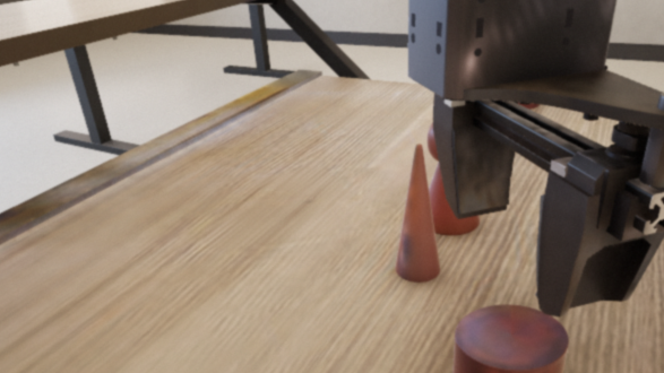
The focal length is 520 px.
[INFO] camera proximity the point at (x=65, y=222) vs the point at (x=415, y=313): The point at (x=415, y=313).
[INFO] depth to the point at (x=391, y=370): 23.0 centimetres.
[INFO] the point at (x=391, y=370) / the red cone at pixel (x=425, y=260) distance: 6.7 centimetres.
